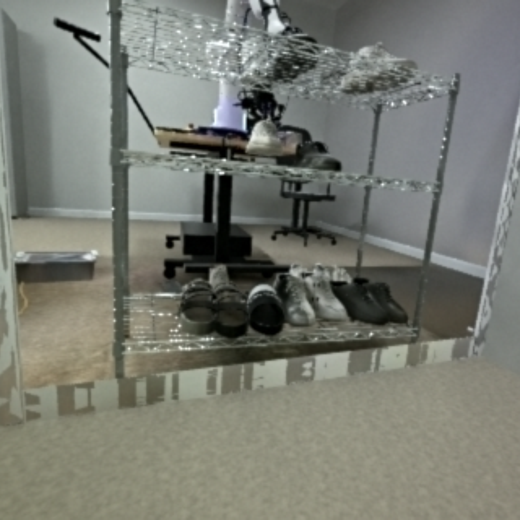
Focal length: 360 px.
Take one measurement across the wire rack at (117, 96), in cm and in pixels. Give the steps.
True span ≈ 99.4 cm
Opposite edges: (112, 189), (443, 185)
Span in pixels = √((443 - 112)² + (189 - 185)²) = 331 px
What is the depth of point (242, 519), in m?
0.598
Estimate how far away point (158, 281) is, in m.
1.869
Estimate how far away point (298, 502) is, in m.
0.638
